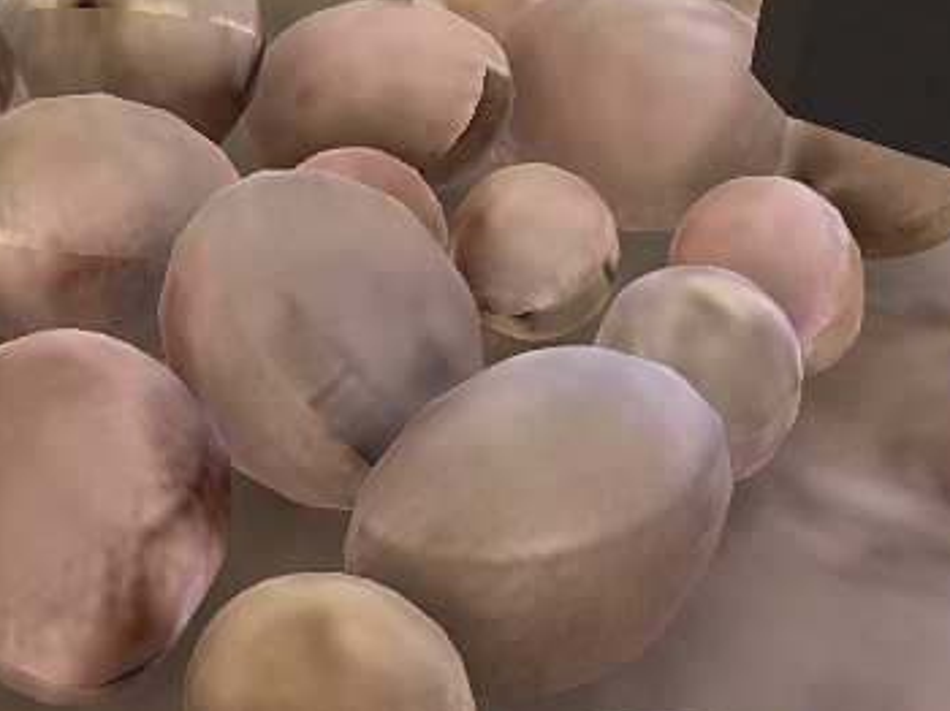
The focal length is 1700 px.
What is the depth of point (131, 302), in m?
0.25
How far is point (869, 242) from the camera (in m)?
0.29
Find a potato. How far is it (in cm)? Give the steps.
Location: (557, 565)
Endpoints: (434, 399), (667, 622)
Apparent span = √((667 - 434)² + (622 - 399)²) = 323 px
Physical span ≈ 3.9 cm
Depth = focal length × physical span / apparent span = 1700 × 3.9 / 323 = 20.5 cm
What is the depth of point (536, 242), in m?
0.27
